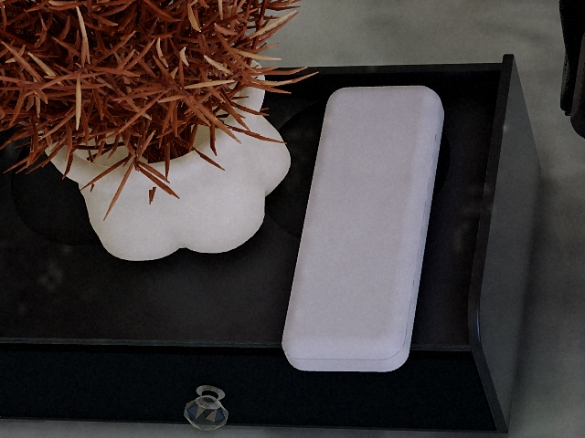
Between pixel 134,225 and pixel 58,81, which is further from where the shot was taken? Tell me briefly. I'd go with pixel 134,225.
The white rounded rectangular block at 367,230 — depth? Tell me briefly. Depth: 843 millimetres.
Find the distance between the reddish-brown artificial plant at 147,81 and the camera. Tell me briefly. 775 millimetres.
